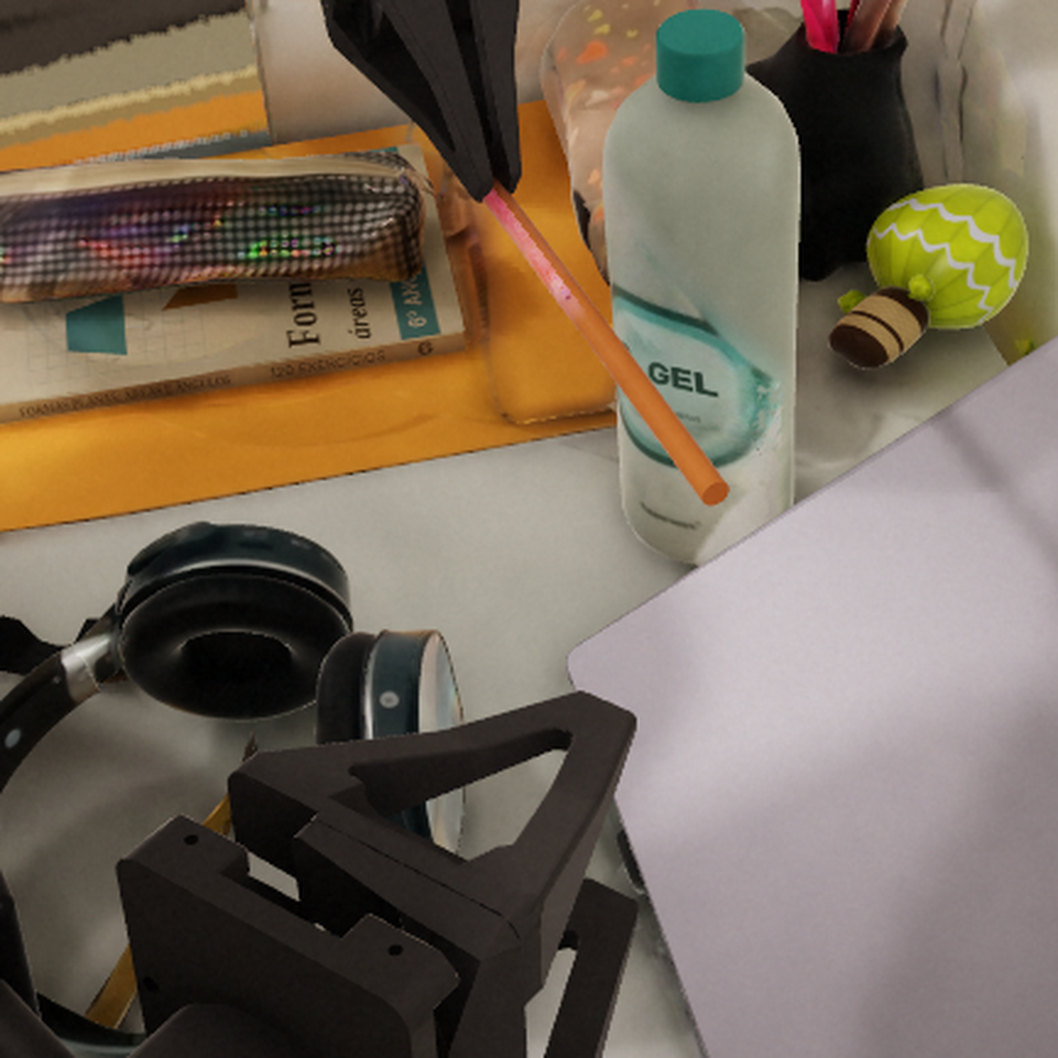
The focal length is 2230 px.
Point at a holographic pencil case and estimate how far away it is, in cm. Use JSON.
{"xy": [18, 253], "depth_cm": 93.8}
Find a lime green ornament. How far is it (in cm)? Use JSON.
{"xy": [978, 241], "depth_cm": 89.2}
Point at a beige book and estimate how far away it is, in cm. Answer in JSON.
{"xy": [300, 329], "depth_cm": 92.6}
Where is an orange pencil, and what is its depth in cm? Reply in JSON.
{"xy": [613, 353], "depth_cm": 56.4}
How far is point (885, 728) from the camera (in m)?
0.691
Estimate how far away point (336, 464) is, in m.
0.882
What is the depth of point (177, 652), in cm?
74.6
